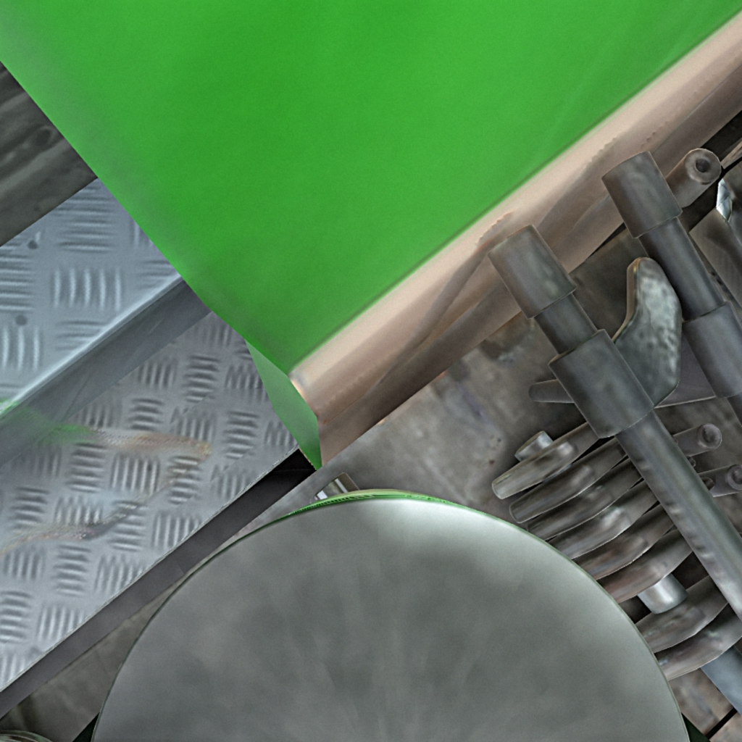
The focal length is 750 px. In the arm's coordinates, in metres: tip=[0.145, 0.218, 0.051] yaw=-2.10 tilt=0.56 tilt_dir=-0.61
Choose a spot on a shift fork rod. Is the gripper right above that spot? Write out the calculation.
Shift fork rod: at (624, 380)
Going straight down, the gripper lands at: (356, 610)
Gap right in the image ≈ 0.075 m
Gap up in the image ≈ 0.068 m
Image right, in the arm's axes = (cos(yaw), sin(yaw)) = (cos(-2.10), sin(-2.10)) = (-0.505, -0.863)
Image up, in the arm's axes = (-sin(yaw), cos(yaw)) = (0.863, -0.505)
Move = gap right · image right + gap up · image up = 0.075 · (-0.505, -0.863) + 0.068 · (0.863, -0.505) = (0.021, -0.099) m
Goal = tip + move = (0.145, 0.218) + (0.021, -0.099) = (0.166, 0.119) m
Distance to move = √(0.021² + (-0.099)²) = 0.101 m
Lined up (within 0.02 m)? 0.101 ≥ 0.02, so no
